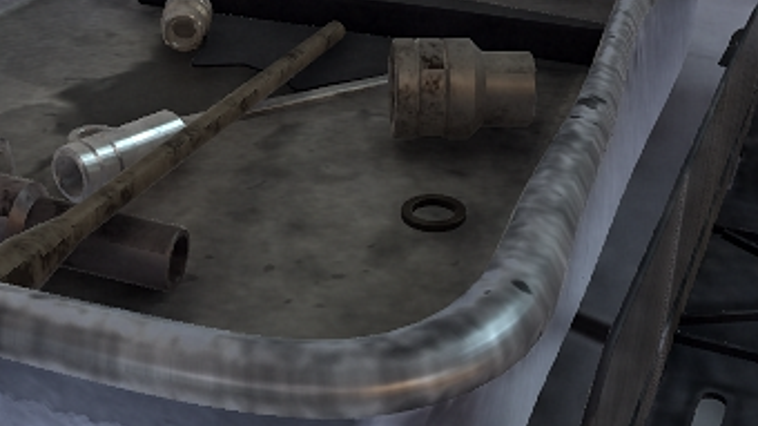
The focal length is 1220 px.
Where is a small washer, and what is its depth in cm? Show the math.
Position in the image: (420, 224)
Endpoints: (401, 213), (465, 213)
Apparent size = 465 - 401 = 64 px
Physical size: about 1.7 cm
Depth = focal length * physical size / apparent size = 1220 * 1.7 / 64 = 32.4 cm
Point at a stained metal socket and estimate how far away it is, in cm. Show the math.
Position in the image: (455, 103)
Endpoints: (387, 88), (537, 88)
Apparent size = 537 - 387 = 150 px
Physical size: about 4.8 cm
Depth = focal length * physical size / apparent size = 1220 * 4.8 / 150 = 39.0 cm
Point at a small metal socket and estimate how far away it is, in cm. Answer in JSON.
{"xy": [179, 27], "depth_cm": 44.5}
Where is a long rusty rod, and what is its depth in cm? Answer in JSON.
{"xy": [1, 266], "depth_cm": 24.8}
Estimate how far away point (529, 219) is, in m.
0.20
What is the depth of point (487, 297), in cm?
18.0
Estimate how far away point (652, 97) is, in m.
0.37
